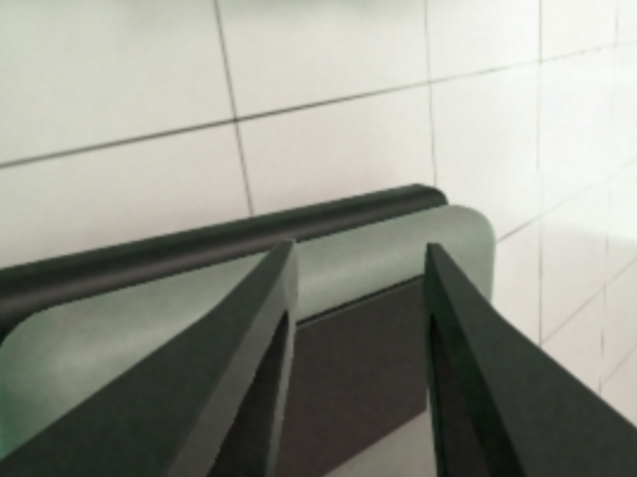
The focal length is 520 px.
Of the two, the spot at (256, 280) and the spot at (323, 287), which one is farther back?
spot at (323, 287)
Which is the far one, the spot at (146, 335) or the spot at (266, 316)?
spot at (146, 335)
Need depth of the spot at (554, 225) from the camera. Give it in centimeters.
103.9
